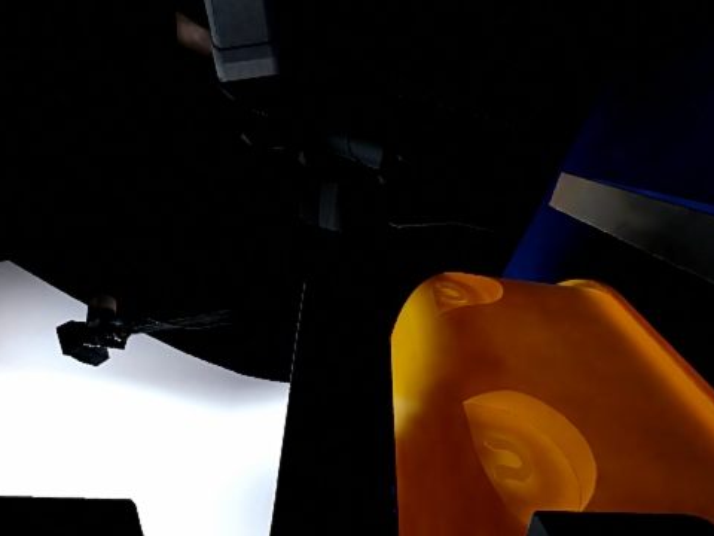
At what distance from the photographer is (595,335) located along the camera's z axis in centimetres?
26.1

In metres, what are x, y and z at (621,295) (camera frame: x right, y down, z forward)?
(0.184, 0.019, 0.297)

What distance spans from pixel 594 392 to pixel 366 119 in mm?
240

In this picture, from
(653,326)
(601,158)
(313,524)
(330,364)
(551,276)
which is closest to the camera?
(313,524)

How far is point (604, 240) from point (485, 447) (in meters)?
0.220

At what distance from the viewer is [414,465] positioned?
24.3 centimetres

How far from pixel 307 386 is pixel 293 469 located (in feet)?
0.091

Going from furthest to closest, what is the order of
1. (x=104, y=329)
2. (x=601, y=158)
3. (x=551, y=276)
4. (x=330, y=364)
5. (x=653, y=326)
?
(x=104, y=329) > (x=551, y=276) > (x=601, y=158) > (x=653, y=326) > (x=330, y=364)

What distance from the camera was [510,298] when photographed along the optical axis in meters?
0.286

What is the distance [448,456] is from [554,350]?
9.1 cm

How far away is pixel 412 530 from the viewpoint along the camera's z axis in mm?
224

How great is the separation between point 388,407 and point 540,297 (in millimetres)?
191

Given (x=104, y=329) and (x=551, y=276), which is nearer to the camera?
(x=551, y=276)

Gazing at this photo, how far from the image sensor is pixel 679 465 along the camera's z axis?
183mm

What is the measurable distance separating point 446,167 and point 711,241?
0.693 ft

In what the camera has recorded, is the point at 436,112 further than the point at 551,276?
No

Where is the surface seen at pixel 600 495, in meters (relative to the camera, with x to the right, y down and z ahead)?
(0.096, 0.090, 0.169)

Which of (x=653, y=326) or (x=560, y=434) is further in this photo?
(x=653, y=326)

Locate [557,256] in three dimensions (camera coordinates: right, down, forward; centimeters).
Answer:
(18.6, -1.1, 39.5)

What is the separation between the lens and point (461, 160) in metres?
0.337

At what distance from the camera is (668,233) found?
0.147 meters

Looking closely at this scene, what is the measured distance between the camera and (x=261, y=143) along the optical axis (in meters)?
0.347

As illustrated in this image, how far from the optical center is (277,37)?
321mm
